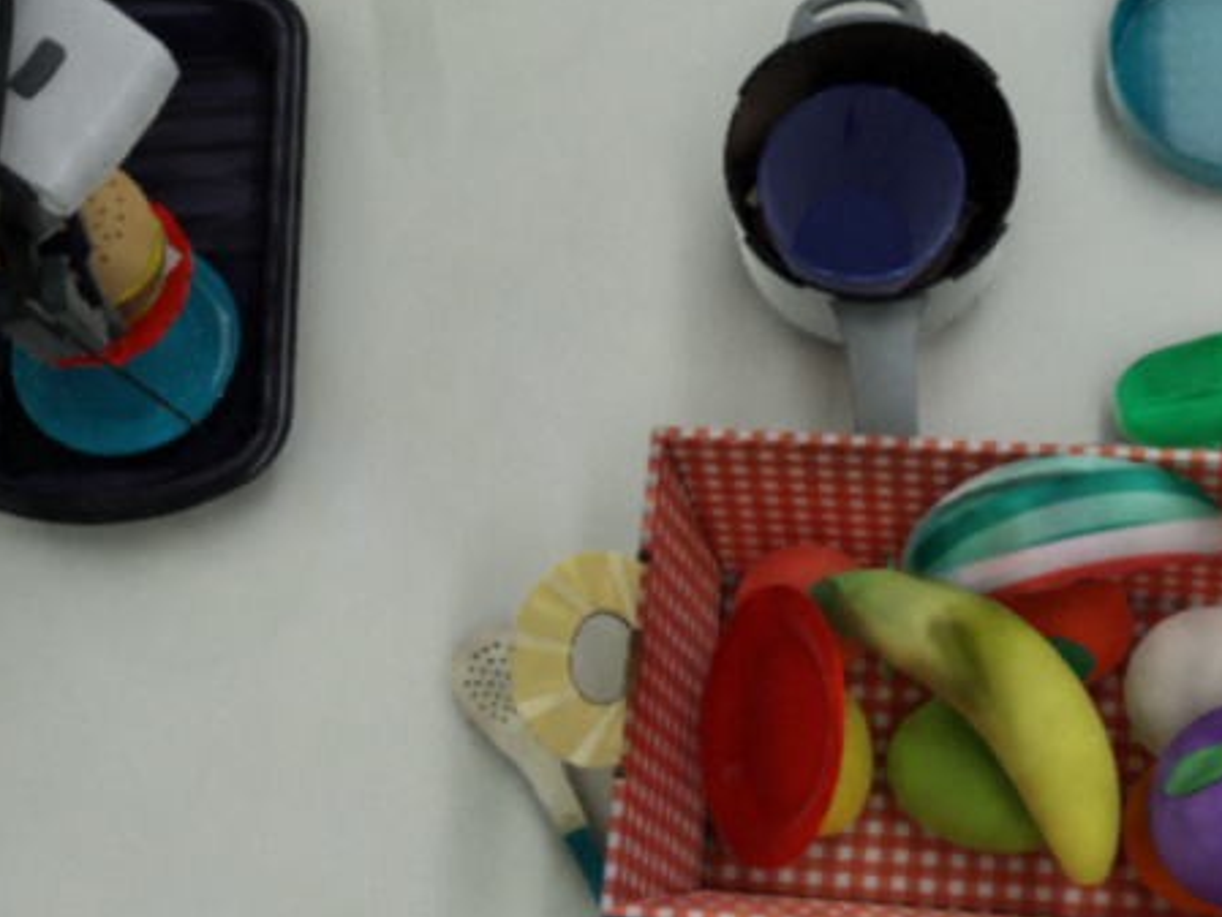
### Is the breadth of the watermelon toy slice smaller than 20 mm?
no

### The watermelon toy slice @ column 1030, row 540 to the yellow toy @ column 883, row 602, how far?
57 mm

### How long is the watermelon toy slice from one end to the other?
110 mm

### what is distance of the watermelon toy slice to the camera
870 mm

